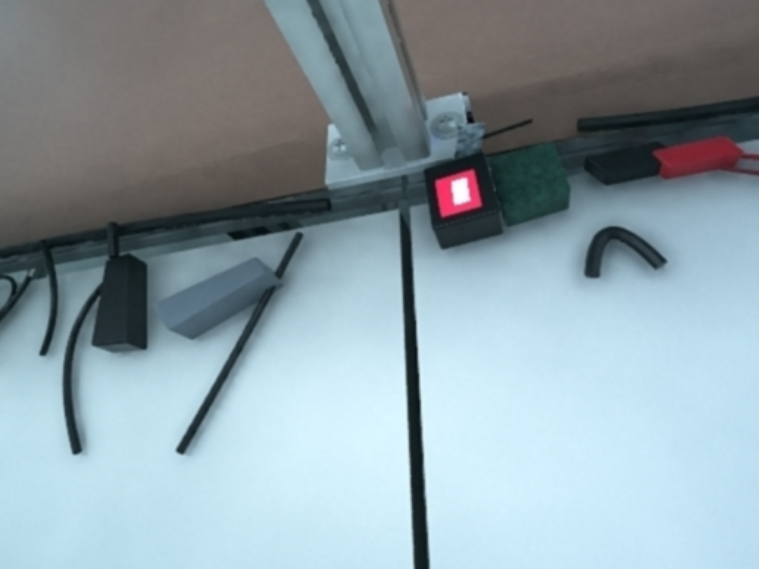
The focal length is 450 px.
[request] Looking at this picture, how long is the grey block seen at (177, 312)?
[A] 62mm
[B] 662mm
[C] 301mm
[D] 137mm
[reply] A
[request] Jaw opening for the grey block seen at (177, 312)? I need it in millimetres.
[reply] 24mm
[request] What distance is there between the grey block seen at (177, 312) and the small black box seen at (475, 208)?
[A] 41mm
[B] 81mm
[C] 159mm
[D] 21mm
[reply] C
